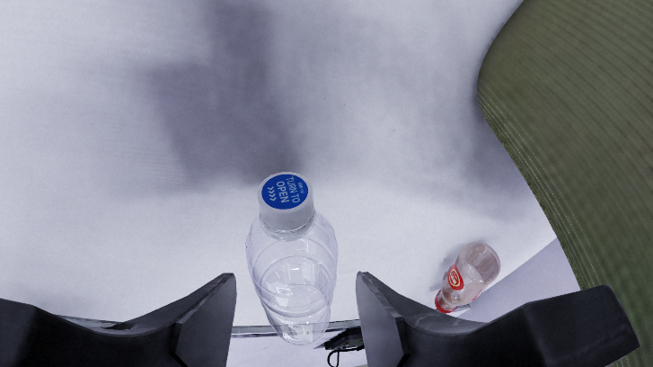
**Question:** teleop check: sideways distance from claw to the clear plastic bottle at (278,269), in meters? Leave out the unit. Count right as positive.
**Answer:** -0.010

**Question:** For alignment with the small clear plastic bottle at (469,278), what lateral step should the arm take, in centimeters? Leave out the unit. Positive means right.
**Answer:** +19.9

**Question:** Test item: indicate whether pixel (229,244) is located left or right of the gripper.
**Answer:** left

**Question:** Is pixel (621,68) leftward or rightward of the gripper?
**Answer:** right

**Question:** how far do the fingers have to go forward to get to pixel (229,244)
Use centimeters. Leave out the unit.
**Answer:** 8.1

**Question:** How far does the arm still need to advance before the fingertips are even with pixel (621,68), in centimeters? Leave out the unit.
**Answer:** 1.2

